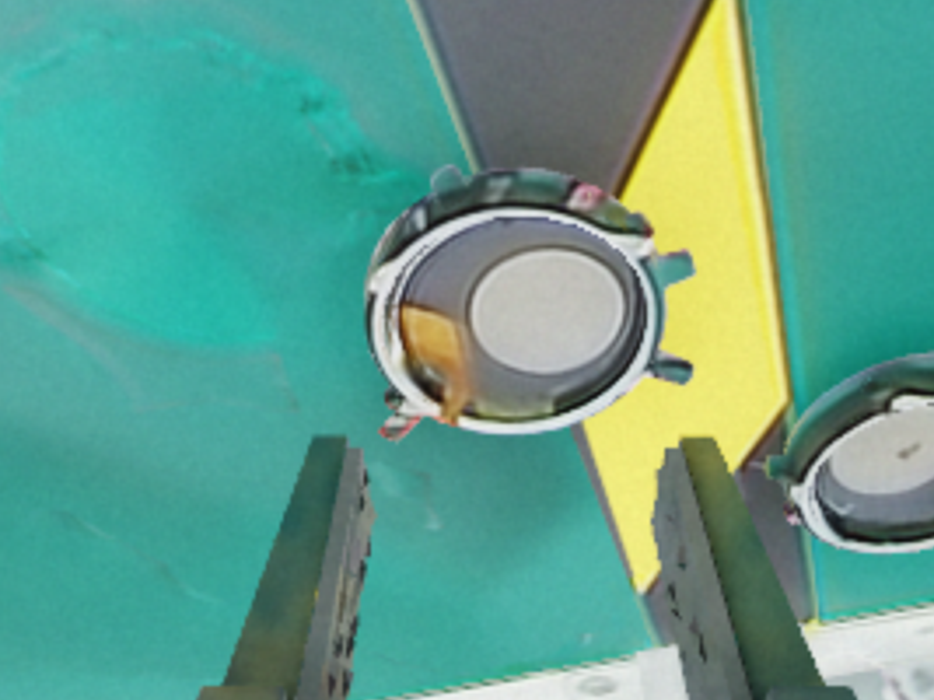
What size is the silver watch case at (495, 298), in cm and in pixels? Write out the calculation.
Real size ≈ 4.5 cm
Edge pixels: (364, 305), (663, 290)
Apparent size = √((663 - 364)² + (305 - 290)²) = 299 px
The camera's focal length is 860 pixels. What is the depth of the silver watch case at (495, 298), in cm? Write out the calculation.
Distance from the camera = focal length × real size / apparent size = 860 × 4.5 / 299 = 12.9 cm
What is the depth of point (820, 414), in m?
0.157
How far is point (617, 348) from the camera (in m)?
0.146
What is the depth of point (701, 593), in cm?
9.0
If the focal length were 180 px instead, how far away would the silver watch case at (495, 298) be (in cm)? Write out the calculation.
Distance from the camera = focal length × real size / apparent size = 180 × 4.5 / 299 = 2.7 cm
